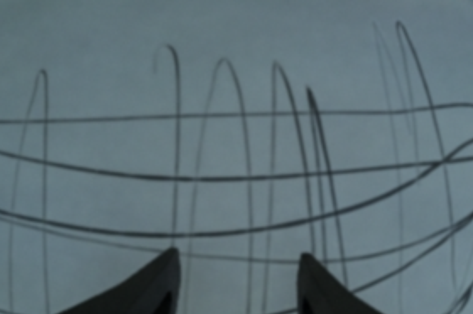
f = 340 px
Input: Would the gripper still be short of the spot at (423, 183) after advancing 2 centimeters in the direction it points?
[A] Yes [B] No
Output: A
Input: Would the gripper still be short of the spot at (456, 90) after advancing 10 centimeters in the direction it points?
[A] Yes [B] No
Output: B
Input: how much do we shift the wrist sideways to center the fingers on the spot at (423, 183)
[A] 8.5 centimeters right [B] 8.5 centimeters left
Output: A
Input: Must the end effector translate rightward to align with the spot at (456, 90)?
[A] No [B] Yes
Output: B
